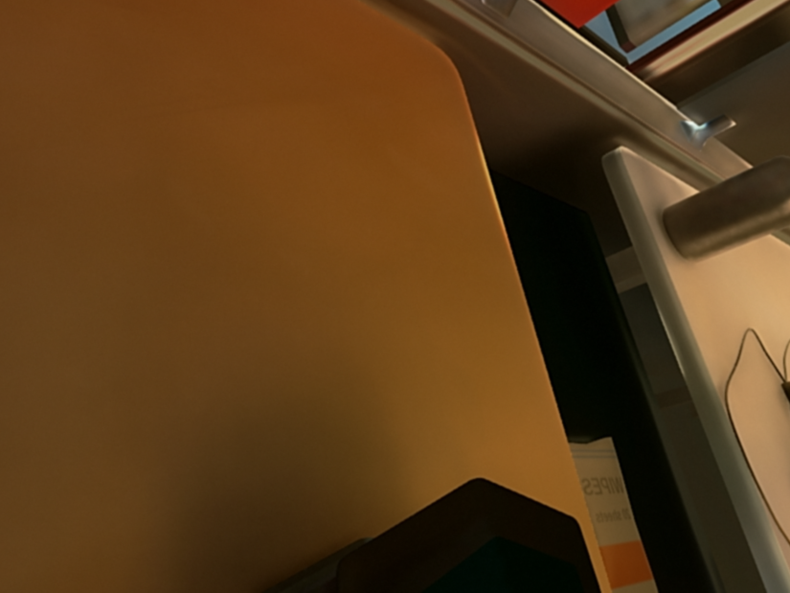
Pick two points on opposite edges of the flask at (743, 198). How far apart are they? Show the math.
True size ≈ 8.2 cm
Edges: (734, 175), (759, 238)
Size in the image = √((759 - 734)² + (238 - 175)²) = 68 px
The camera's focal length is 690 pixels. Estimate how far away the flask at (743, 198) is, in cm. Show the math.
Distance = focal length · true size / size in the image = 690 · 8.2 / 68 = 83.2 cm
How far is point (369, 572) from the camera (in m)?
0.254
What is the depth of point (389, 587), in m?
0.255
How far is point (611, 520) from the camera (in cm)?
76.2
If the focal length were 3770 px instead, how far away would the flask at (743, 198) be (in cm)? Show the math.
Distance = focal length · true size / size in the image = 3770 · 8.2 / 68 = 454.6 cm
